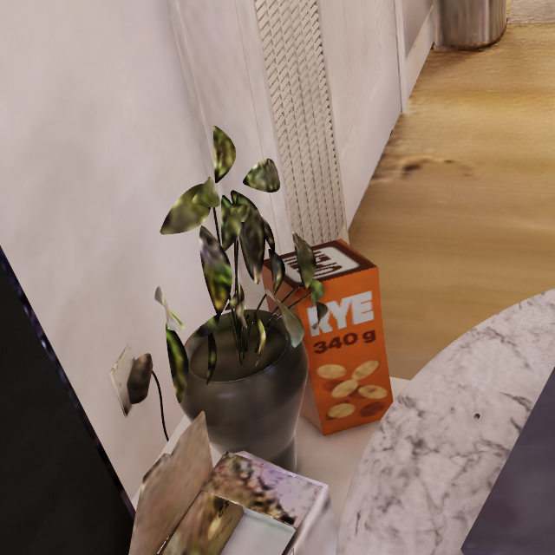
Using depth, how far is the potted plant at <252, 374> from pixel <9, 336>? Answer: 370 mm
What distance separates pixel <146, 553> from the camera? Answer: 1015 mm
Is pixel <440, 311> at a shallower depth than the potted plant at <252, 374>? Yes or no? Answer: no
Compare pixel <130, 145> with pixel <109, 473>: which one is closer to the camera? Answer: pixel <109, 473>
